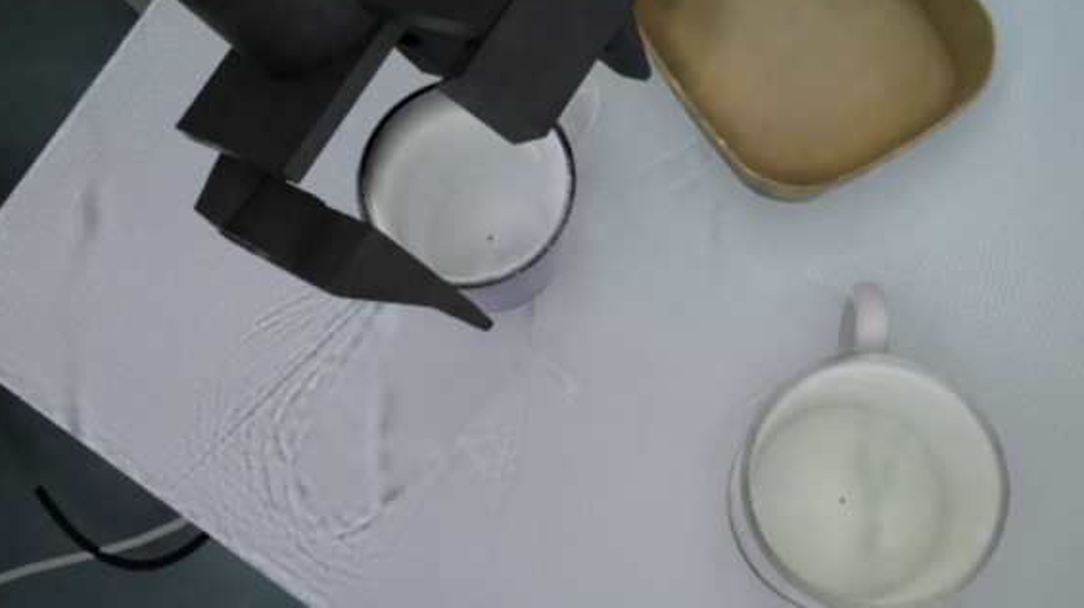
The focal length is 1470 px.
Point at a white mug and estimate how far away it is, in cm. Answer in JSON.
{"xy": [843, 513], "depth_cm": 55.6}
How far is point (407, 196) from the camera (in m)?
0.571
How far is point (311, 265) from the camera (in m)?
0.381
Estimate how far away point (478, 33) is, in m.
0.311
